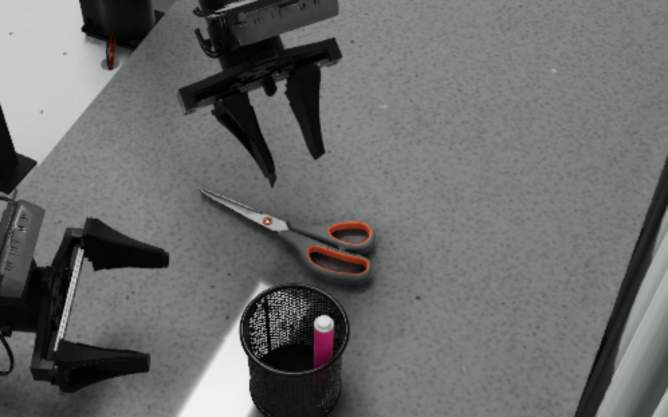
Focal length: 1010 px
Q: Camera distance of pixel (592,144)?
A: 111.7 cm.
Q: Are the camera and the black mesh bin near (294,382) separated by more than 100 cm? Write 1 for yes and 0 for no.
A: 0
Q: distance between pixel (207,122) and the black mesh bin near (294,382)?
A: 39.6 cm.
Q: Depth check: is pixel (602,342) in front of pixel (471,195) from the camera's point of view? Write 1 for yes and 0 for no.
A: 0
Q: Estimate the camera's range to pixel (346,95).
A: 115.7 cm.
